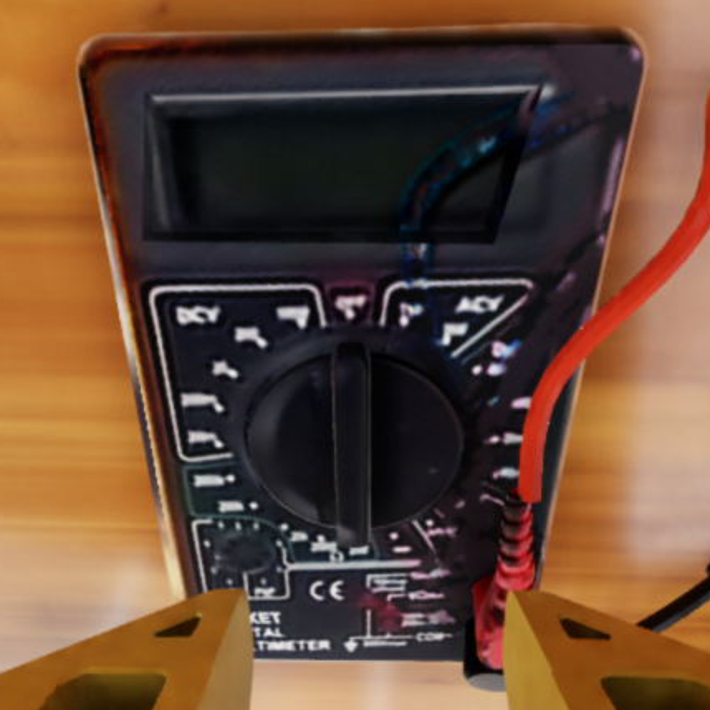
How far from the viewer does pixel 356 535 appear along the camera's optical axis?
0.113 metres

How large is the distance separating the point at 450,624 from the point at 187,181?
0.102 meters

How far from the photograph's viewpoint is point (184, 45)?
0.276 feet

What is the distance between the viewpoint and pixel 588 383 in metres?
0.135

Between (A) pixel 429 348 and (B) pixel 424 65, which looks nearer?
(B) pixel 424 65

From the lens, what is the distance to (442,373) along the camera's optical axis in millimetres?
107

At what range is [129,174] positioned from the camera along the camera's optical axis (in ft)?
0.301

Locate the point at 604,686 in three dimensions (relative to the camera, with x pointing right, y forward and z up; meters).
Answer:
(0.025, 0.066, -0.033)

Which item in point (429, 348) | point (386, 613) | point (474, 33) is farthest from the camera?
point (386, 613)

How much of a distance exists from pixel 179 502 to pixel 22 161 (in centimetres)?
6.8

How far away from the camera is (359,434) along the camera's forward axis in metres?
0.103

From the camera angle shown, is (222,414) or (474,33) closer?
(474,33)

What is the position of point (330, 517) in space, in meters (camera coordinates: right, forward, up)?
(-0.005, 0.119, -0.030)

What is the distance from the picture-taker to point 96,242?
0.121m

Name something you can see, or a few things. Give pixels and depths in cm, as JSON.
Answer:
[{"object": "red test plug", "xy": [497, 585], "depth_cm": 11.4}, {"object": "red probe cable", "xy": [647, 282], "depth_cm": 9.1}]

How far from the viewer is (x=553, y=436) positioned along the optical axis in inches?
4.45

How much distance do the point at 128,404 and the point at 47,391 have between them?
18 mm

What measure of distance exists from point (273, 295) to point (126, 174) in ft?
0.091
